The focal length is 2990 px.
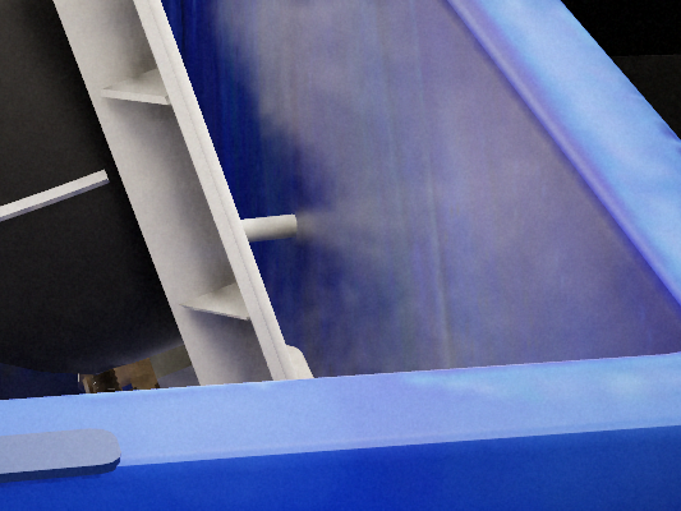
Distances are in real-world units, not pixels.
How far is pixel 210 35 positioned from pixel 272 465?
366mm

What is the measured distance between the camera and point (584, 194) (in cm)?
44.8

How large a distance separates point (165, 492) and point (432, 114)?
175 millimetres

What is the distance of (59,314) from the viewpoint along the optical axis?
500 millimetres

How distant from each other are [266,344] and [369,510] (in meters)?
0.11

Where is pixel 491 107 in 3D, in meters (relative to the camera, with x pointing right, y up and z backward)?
(0.025, 0.024, -0.493)

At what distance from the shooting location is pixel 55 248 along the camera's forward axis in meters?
0.49

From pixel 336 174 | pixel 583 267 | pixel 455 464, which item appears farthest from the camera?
pixel 336 174

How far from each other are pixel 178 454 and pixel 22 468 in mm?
19

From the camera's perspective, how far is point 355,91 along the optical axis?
0.58 m

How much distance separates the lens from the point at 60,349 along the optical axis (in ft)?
1.67

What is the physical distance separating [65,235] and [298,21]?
0.500 ft

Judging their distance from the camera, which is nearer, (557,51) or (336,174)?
(557,51)

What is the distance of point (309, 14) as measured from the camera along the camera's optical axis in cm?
62.0

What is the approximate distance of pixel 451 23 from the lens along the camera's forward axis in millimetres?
514

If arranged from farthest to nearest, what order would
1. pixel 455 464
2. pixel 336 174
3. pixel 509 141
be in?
1. pixel 336 174
2. pixel 509 141
3. pixel 455 464

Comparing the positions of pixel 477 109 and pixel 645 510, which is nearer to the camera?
pixel 645 510

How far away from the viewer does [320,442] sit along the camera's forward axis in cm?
37.1

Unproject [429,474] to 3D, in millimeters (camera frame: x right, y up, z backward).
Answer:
(11, -27, -373)

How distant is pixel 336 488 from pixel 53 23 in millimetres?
138

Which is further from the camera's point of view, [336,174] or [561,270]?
[336,174]

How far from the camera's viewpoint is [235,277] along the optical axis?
479mm

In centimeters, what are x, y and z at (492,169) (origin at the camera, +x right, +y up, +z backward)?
(2.5, 1.4, -49.4)
